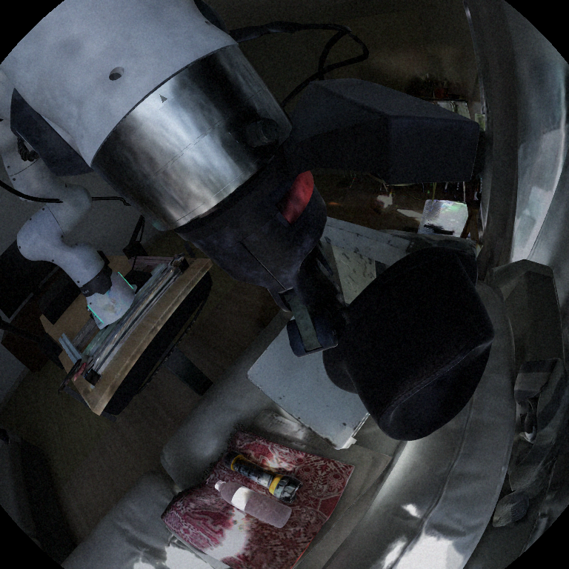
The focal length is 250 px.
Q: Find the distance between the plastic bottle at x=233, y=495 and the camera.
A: 42.4 cm
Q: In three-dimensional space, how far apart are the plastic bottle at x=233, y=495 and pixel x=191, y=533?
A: 15.0 cm
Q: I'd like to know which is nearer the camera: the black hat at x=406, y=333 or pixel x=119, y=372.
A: The black hat at x=406, y=333
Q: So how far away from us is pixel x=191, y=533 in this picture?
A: 33.0 cm
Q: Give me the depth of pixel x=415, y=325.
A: 18.2 cm
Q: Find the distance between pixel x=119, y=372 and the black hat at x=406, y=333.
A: 66.3 cm
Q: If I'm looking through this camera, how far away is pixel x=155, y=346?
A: 66.3 cm
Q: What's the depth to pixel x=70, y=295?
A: 93.9 cm
